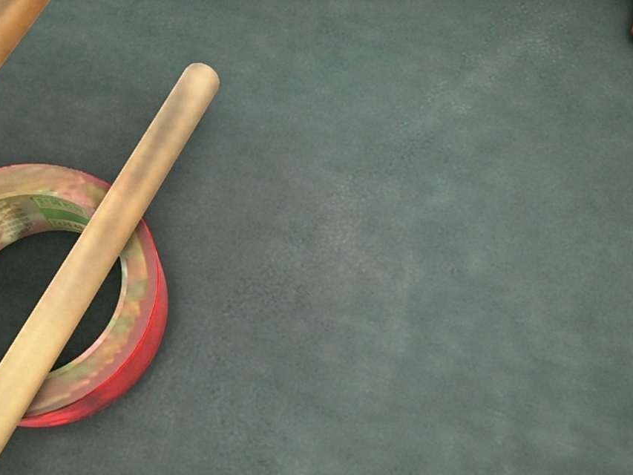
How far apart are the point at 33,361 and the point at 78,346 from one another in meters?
0.06

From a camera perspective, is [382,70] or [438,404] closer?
[438,404]

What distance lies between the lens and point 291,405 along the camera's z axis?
28.6 centimetres

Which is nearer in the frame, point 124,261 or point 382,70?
point 124,261

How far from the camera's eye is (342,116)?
0.34 m

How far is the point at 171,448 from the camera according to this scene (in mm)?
273

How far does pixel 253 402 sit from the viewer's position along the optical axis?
0.28 metres

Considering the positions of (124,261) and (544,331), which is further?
(544,331)

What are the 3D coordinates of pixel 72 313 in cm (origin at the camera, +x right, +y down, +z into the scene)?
(-9.0, 2.8, 23.3)

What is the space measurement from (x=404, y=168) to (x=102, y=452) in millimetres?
197

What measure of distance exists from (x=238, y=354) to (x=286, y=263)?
0.161ft

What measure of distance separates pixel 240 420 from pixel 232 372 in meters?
0.02

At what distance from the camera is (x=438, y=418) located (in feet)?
0.96

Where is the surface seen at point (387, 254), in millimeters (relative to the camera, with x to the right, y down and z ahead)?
(35, 8, 316)

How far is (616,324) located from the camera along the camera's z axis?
31.9 centimetres

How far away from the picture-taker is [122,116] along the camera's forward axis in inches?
12.77

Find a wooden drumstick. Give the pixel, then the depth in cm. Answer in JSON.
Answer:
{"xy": [33, 359], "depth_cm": 22.4}

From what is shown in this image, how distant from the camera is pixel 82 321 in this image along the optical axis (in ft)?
0.94
